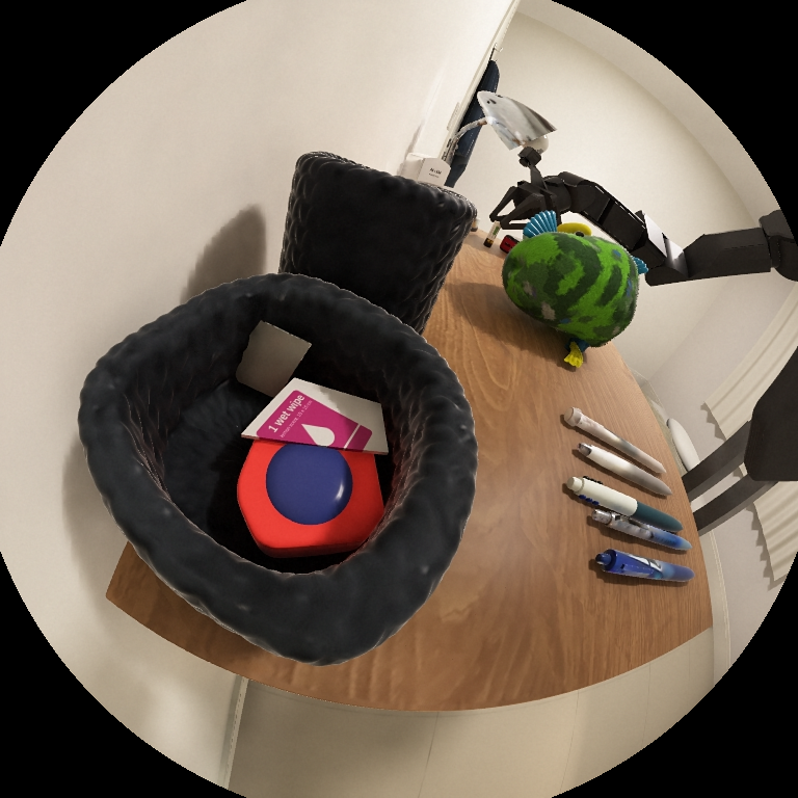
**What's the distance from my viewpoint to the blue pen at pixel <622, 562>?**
10.1cm.

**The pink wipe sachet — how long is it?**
3.6cm.

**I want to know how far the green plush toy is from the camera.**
20.3cm.

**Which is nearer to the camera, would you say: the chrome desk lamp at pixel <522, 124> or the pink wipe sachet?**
The pink wipe sachet.

